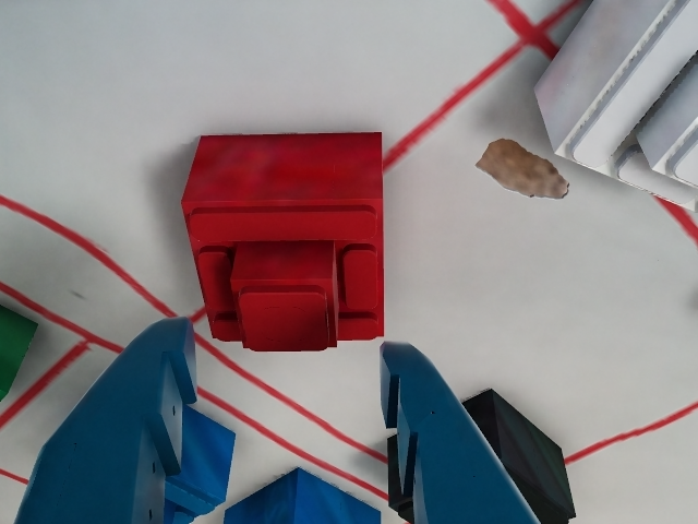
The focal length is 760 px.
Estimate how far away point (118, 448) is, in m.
0.084
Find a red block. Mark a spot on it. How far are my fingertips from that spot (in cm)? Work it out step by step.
Where the fingertips would meet: pixel (283, 339), depth: about 10.8 cm
Red block: pixel (299, 201), depth: about 11.8 cm
Forward = object depth - fingertip depth = 11.8 - 10.8 = 1.0 cm
Right of the fingertips: about 0.2 cm
Down from the fingertips: about -2.0 cm
Distance = sqrt(forward^2 + right^2 + down^2) = sqrt(1.0^2 + 0.2^2 + (-2.0)^2) = 2.2 cm
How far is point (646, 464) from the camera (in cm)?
19.9
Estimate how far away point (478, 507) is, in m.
0.080
